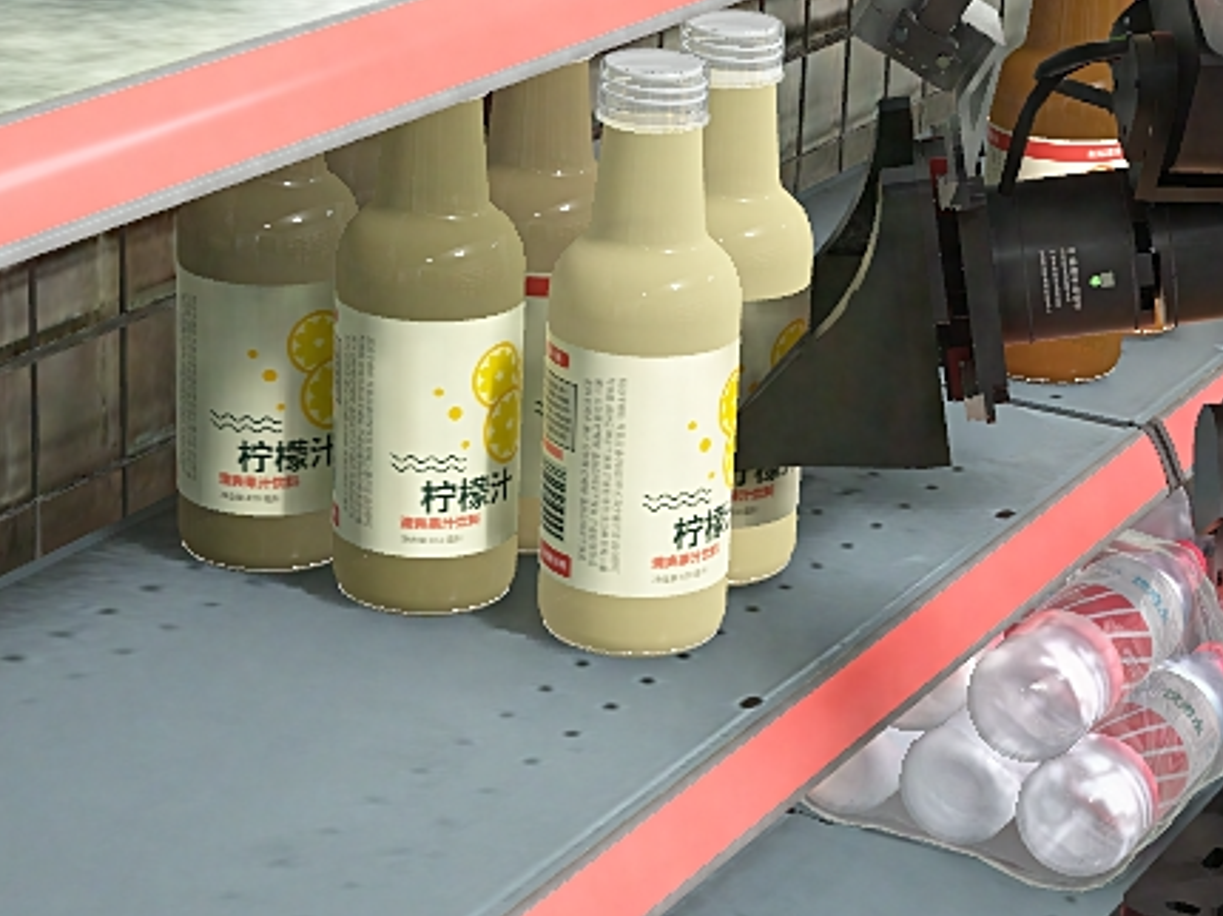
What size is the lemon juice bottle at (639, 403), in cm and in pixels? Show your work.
Physical span: about 18.3 cm
Endpoints: (628, 656), (653, 114)
Span in pixels = sqrt((653 - 628)^2 + (656 - 114)^2) = 543 px
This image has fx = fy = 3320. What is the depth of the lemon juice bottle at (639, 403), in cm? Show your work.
Depth = focal length * physical span / span in pixels = 3320 * 18.3 / 543 = 111.9 cm
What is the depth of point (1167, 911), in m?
0.930
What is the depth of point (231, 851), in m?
0.972
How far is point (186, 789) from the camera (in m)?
1.010
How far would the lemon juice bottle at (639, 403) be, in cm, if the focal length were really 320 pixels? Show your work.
Depth = focal length * physical span / span in pixels = 320 * 18.3 / 543 = 10.8 cm
